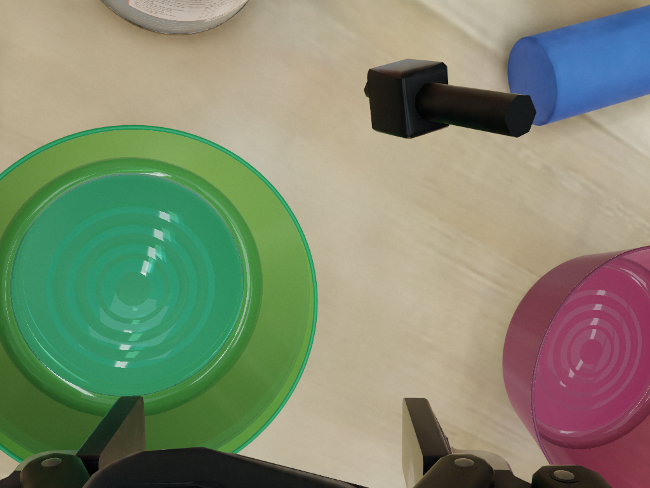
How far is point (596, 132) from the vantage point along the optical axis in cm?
35.0

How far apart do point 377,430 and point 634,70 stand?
0.195m

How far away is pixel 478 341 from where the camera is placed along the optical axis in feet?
1.142

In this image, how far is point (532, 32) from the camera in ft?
1.095

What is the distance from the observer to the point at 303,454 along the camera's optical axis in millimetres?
331

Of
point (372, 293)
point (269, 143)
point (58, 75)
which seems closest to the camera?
point (58, 75)

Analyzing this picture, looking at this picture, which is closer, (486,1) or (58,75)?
(58,75)

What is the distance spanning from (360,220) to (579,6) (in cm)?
14.4

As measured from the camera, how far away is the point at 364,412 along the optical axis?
337 mm

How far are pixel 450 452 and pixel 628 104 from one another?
253 millimetres

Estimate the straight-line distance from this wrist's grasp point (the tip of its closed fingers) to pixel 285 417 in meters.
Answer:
0.131

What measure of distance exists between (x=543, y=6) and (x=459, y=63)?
0.160 ft

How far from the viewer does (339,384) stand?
331mm

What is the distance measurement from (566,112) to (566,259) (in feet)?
0.263

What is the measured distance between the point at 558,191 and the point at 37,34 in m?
0.239

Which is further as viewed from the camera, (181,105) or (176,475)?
(181,105)

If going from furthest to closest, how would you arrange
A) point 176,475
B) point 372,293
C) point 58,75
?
point 372,293
point 58,75
point 176,475

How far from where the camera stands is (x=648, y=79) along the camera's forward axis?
1.028 ft

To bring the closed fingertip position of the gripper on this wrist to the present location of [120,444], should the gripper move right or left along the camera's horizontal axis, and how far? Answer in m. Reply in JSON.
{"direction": "left", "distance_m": 0.034}

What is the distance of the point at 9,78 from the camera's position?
27.7 centimetres

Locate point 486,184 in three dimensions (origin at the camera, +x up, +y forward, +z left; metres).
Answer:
(0.028, 0.338, -0.075)

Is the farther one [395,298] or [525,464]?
[525,464]

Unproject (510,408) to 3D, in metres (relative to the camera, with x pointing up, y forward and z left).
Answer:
(-0.081, 0.358, -0.091)

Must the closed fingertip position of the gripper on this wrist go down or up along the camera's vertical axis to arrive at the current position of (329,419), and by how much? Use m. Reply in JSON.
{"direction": "down", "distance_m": 0.030}

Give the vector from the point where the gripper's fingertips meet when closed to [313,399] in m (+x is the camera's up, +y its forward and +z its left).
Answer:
(-0.021, 0.130, -0.008)

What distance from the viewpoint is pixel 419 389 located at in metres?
0.343

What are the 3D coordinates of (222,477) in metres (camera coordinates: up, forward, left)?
(-0.029, 0.089, 0.013)
